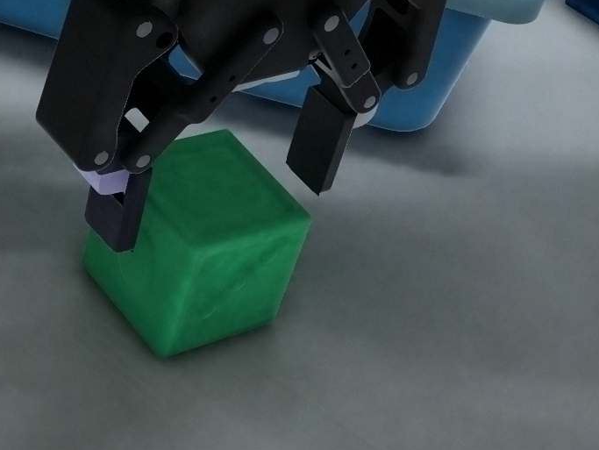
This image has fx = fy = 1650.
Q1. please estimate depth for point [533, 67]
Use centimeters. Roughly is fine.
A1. 82 cm

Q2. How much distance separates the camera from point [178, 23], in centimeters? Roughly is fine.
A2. 51 cm

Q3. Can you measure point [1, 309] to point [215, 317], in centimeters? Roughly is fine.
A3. 8 cm

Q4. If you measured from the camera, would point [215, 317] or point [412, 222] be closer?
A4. Point [215, 317]

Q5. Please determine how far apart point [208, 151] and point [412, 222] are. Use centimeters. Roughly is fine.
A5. 13 cm

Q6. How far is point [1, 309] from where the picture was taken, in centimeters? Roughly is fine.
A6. 58 cm

